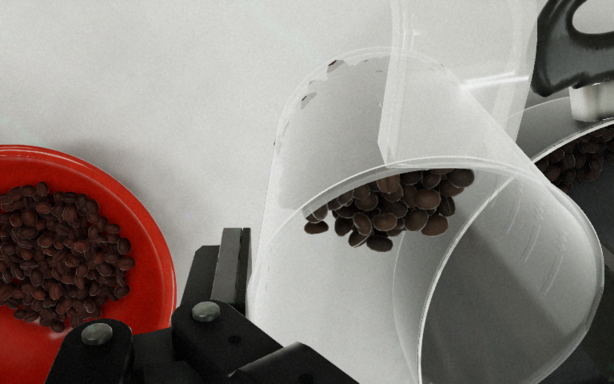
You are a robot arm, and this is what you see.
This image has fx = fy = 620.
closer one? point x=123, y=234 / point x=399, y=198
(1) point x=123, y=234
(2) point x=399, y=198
(2) point x=399, y=198
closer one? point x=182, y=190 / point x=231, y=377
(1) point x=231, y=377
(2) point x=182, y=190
(1) point x=231, y=377
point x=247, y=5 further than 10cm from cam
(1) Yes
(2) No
(1) Yes
